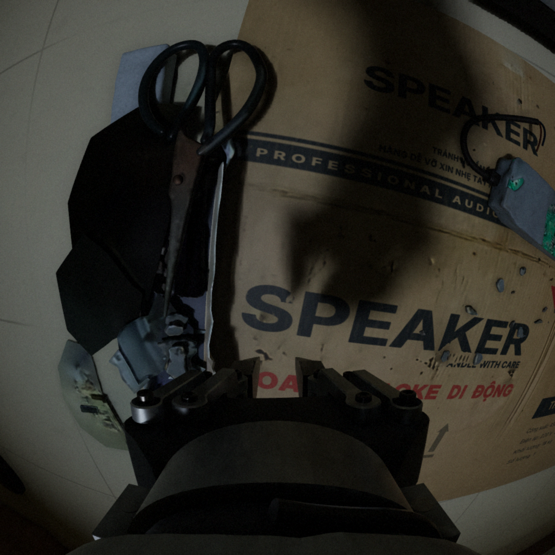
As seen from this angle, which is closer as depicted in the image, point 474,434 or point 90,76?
point 90,76

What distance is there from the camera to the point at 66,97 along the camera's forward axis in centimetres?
22.6

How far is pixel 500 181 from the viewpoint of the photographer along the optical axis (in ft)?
0.730

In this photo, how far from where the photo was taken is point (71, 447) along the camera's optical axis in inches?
14.23

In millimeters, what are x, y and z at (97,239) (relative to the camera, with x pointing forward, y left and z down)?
(233, 170, -36)

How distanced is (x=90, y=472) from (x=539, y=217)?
0.798 m

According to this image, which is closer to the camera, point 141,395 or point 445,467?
point 141,395

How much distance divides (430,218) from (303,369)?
208 millimetres

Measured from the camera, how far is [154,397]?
0.253 feet

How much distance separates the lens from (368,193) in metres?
0.249

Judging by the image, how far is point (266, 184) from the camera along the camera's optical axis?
248 millimetres

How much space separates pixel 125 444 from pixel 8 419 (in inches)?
13.49

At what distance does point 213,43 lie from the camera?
0.218 meters

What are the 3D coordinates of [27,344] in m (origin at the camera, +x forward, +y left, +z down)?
(0.309, 0.376, 0.102)

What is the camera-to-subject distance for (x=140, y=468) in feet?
0.206

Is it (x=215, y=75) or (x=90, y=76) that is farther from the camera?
(x=90, y=76)

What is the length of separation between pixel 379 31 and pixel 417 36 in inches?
1.76
